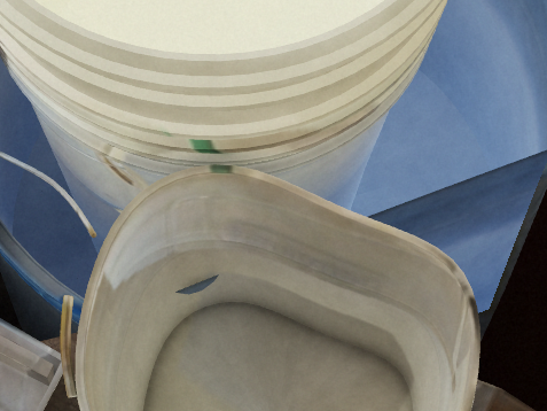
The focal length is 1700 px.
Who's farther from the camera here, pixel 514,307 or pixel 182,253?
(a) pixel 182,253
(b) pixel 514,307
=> b
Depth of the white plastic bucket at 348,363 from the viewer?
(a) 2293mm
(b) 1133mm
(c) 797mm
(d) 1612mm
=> b
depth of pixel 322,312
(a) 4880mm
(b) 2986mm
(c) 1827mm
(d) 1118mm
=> d
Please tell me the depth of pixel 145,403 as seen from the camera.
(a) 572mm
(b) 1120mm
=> b
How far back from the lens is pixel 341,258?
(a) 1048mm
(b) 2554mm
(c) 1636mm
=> a
